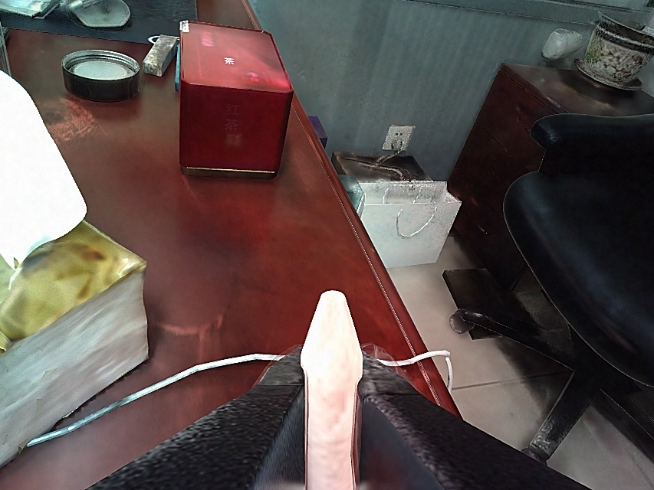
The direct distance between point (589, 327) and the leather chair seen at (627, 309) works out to 0.070 metres.
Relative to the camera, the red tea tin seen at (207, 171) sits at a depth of 0.446 metres.
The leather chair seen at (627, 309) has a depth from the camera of 0.857 metres.
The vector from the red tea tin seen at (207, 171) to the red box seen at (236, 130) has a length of 0.052 metres.
